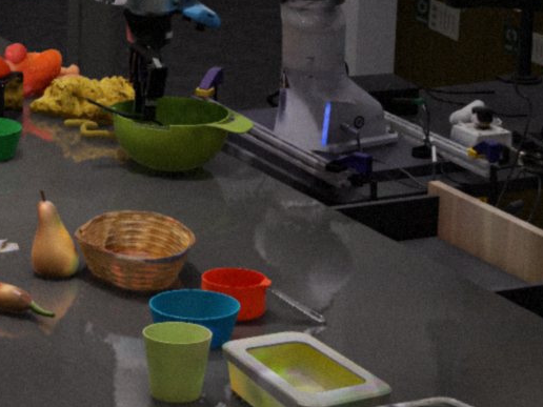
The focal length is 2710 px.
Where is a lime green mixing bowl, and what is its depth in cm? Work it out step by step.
Pixel: (186, 138)
Edges: (120, 145), (246, 118)
Apparent size = sqrt((246 - 120)^2 + (145 - 118)^2) = 129 px
Physical size ≈ 20.5 cm
Distance from the camera = focal length * physical size / apparent size = 2710 * 20.5 / 129 = 430.7 cm
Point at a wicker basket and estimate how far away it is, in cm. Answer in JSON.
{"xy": [132, 264], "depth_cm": 369.3}
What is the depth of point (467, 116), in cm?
488.3
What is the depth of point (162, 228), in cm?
388.5
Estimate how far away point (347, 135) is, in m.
4.734
